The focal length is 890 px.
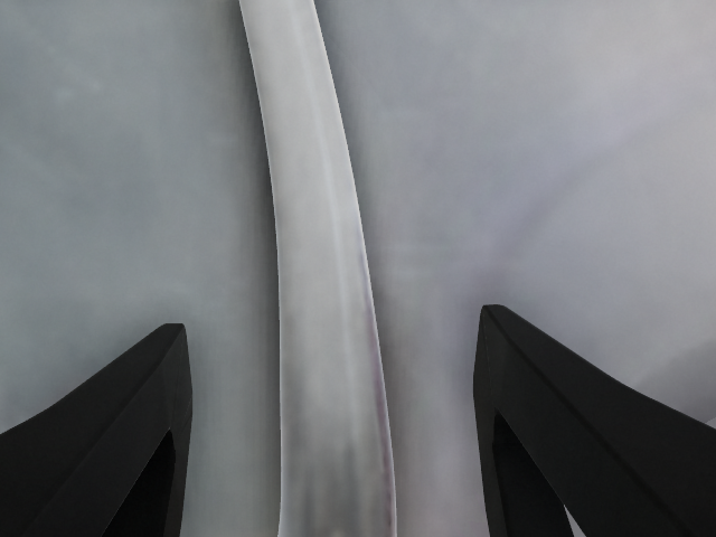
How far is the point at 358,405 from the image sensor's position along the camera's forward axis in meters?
0.119

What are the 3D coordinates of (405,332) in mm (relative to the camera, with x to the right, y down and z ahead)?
(7, 10, 140)

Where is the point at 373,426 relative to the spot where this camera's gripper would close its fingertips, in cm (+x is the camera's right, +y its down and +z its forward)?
(0.6, 1.0, 0.0)

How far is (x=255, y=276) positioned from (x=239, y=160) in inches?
0.71

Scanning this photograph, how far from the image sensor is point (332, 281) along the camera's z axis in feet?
0.387

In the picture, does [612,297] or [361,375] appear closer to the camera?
[361,375]

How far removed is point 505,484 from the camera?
10.4cm

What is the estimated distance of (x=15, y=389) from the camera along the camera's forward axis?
0.138 m

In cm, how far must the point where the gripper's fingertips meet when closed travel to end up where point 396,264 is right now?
2.4

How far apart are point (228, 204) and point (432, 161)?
32 mm

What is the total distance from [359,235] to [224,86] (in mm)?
33

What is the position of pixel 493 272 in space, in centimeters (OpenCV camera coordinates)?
(2.1, 0.1, 13.9)

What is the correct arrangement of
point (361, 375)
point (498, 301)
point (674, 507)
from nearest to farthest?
point (674, 507), point (361, 375), point (498, 301)

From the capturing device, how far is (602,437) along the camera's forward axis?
7.1cm

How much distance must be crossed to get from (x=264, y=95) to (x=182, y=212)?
2.7cm

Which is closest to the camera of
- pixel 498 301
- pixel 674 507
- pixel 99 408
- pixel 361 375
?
pixel 674 507

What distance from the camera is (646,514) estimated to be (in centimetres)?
6.2

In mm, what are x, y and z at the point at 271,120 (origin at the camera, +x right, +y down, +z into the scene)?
(-11, -19, 117)

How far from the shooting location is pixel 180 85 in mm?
133

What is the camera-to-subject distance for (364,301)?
0.120m

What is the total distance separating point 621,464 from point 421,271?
0.243 ft

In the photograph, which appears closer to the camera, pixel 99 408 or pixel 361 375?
pixel 99 408

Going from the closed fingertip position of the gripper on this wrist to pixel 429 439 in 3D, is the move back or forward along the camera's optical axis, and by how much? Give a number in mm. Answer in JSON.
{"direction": "forward", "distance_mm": 22}

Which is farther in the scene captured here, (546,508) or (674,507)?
(546,508)

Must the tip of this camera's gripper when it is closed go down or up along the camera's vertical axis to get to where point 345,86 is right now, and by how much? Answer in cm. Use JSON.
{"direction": "up", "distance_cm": 3.9}

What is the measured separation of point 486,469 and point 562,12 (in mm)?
68

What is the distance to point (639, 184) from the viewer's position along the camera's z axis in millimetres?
137
